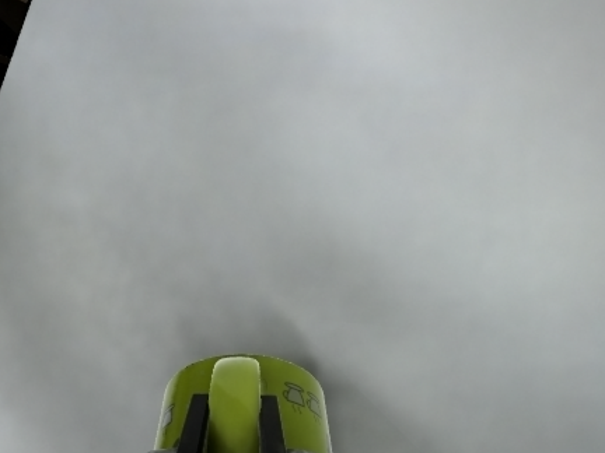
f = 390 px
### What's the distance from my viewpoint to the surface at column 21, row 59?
0.30 m.

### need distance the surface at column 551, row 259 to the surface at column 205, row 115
0.19 m.

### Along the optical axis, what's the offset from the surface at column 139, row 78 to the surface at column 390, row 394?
-0.05 m.

